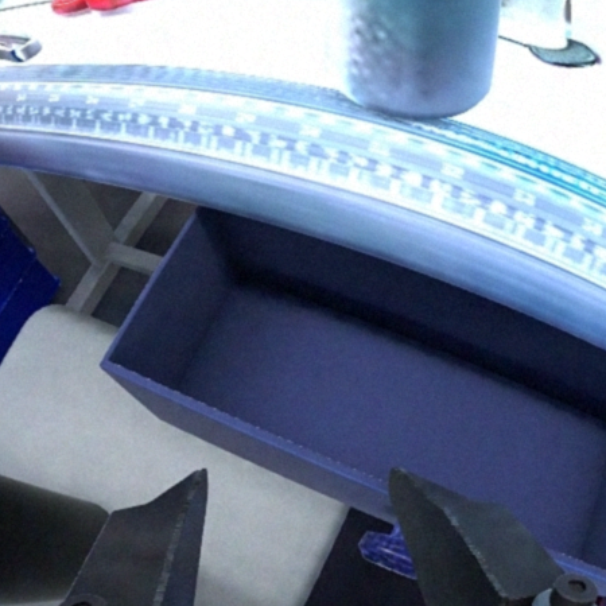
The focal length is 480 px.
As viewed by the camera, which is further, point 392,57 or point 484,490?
point 484,490

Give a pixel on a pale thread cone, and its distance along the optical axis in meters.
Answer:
(434, 31), 0.127 meters

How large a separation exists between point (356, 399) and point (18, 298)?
90.4cm

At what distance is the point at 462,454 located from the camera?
0.701 feet

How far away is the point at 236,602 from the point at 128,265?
0.694 m

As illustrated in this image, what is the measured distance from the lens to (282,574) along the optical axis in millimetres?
483

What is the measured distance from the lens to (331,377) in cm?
23.6

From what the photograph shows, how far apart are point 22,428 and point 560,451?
25.79 inches

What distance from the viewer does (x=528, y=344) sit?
19.9cm

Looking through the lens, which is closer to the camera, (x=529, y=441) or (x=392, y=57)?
(x=392, y=57)

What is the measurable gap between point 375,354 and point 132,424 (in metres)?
0.445

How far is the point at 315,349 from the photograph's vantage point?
0.244 meters

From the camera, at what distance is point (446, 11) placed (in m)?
0.121

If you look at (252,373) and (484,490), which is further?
(252,373)

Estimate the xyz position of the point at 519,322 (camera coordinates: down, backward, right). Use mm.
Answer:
(6, -190, 91)

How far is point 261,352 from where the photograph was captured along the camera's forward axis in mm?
244

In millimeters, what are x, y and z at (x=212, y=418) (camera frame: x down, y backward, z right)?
(39, -157, -31)

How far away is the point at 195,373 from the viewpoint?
240mm
